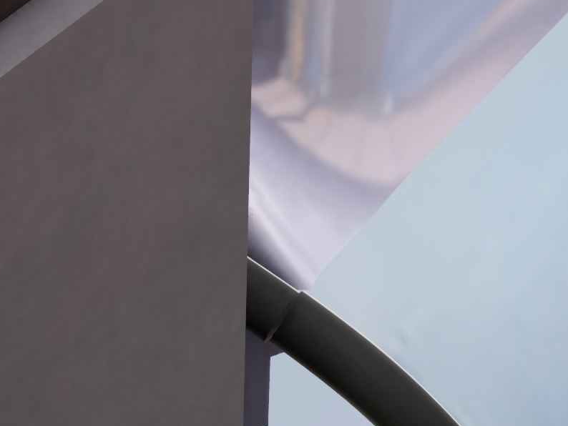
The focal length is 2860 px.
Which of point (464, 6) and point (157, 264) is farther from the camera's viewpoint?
point (464, 6)

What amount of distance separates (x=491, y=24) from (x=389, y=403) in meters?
0.111

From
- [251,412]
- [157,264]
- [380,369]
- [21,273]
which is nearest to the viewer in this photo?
[21,273]

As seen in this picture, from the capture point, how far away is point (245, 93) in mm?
552

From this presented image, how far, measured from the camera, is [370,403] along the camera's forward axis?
2.159ft

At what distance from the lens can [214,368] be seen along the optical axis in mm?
592

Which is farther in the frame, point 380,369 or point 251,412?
point 251,412

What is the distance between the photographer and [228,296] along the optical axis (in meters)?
0.584

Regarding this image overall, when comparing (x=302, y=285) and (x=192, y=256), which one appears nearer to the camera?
(x=192, y=256)

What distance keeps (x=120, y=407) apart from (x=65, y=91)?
91 mm

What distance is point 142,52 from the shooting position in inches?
20.21

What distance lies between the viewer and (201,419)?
59.8 cm

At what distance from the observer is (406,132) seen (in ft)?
2.267

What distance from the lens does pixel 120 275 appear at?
54.2 centimetres

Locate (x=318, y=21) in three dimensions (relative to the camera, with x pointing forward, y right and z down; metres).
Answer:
(0.652, 0.008, -0.044)

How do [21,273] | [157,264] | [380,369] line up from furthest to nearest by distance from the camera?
[380,369] > [157,264] > [21,273]

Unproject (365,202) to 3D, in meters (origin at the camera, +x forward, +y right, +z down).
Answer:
(0.682, 0.019, -0.002)

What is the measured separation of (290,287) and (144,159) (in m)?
0.137

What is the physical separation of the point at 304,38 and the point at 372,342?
0.073m

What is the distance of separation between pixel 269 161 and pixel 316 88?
21 millimetres

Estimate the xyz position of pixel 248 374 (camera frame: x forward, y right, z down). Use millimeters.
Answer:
(693, -9, 39)

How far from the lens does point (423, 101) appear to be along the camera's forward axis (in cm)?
69.5
